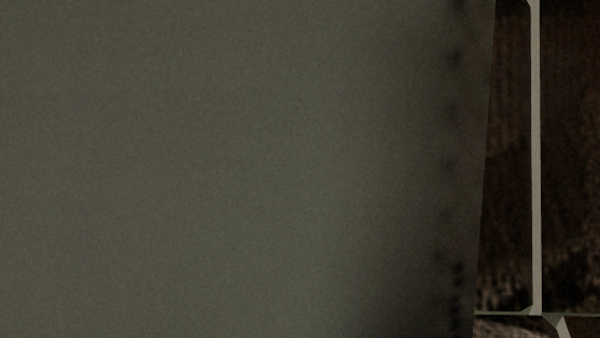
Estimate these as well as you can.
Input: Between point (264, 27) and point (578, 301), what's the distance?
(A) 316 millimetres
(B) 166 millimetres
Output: (A) 316 millimetres
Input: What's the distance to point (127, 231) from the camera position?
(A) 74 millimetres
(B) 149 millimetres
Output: (B) 149 millimetres
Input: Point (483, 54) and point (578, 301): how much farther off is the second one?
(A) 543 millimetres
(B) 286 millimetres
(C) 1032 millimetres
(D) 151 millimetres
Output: (B) 286 millimetres
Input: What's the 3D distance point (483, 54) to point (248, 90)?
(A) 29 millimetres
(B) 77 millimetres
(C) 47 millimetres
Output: (A) 29 millimetres
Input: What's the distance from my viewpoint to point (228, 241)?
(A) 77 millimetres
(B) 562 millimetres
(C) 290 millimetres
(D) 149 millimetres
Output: (D) 149 millimetres
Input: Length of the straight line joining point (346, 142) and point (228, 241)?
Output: 20 millimetres
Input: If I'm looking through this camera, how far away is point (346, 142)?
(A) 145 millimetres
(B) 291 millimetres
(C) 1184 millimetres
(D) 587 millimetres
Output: (A) 145 millimetres
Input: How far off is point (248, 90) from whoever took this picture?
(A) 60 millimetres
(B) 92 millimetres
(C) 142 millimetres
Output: (C) 142 millimetres
